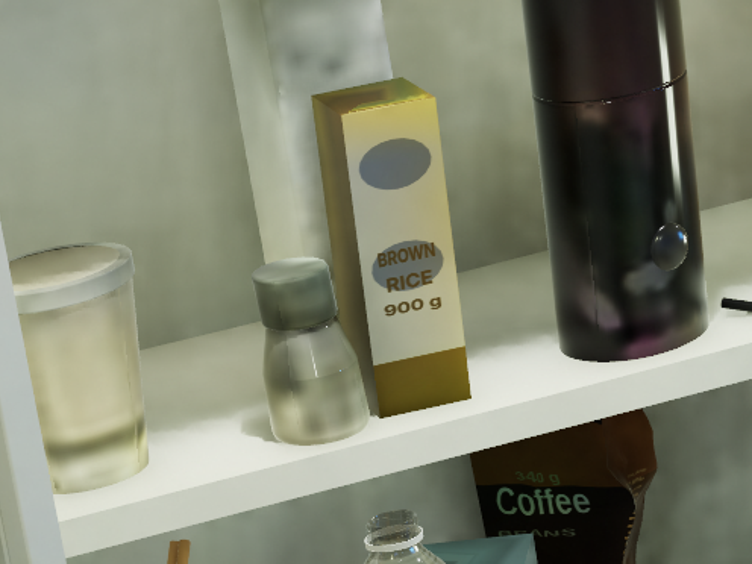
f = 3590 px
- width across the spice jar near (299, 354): 0.04 m
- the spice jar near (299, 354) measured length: 0.09 m
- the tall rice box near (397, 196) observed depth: 1.69 m
